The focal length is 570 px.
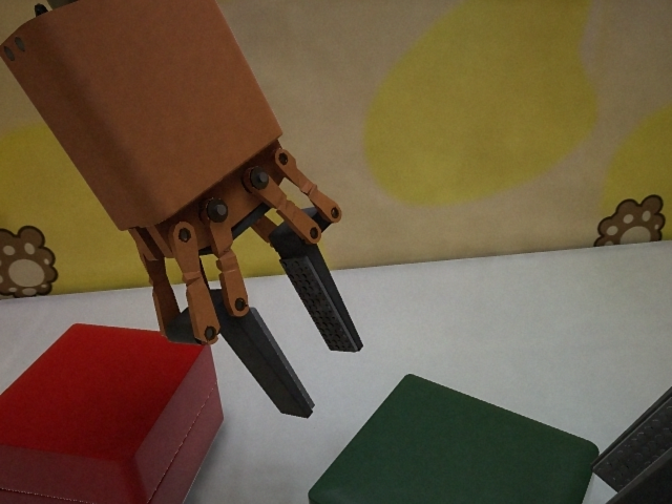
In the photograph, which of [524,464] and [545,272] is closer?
[524,464]

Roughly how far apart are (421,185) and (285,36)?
19.3cm

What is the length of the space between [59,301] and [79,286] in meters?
0.024

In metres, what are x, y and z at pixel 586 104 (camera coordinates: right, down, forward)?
(0.246, -0.145, 0.561)

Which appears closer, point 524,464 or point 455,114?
point 524,464

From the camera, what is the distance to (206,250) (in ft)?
0.816

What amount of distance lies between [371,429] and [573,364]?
0.228m

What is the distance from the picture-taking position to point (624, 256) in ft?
1.944

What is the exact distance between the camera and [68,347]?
367 millimetres

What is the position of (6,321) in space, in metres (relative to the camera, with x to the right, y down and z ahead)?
(-0.314, 0.067, 0.544)

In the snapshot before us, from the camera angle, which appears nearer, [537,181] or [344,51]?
[344,51]

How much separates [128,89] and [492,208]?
44.5 cm

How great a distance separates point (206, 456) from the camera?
0.385 m

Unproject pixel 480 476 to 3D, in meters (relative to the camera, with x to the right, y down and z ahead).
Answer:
(0.067, 0.104, 0.264)

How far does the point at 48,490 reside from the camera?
310mm

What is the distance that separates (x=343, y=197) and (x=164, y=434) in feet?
1.029

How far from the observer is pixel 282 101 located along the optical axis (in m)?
0.526

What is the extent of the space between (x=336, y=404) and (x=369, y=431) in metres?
0.131

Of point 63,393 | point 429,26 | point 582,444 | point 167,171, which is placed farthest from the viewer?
point 429,26

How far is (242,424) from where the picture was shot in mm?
409

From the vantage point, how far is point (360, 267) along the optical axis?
60.4 cm

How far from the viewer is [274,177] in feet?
0.896

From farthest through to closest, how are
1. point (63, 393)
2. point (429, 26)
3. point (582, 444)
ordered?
point (429, 26), point (63, 393), point (582, 444)
